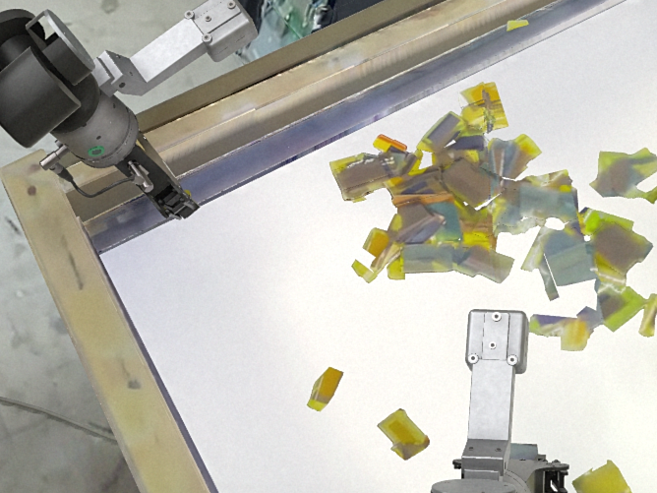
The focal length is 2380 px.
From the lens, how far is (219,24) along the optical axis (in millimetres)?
1895

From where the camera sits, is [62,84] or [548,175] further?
[548,175]

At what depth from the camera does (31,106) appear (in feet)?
5.914

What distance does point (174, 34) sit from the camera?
6.234 ft

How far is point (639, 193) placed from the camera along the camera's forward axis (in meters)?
2.004

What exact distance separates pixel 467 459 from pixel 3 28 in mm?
494

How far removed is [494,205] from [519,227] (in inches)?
1.24

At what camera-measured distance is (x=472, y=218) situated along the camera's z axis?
2.014 metres

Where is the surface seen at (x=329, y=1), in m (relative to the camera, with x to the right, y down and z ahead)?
(0.002, -0.296, 2.873)

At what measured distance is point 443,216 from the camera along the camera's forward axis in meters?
2.015

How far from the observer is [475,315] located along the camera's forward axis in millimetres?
1733

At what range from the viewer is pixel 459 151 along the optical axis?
2048 millimetres

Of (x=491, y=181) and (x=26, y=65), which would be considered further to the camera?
(x=491, y=181)

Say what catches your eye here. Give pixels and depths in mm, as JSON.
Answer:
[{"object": "yellow rectangular slab", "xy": [406, 431], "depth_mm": 1924}]

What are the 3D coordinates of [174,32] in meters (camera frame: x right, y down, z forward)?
(-0.123, -0.171, 1.901)

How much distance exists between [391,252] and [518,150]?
0.143 metres

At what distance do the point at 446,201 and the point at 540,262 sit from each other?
101 mm
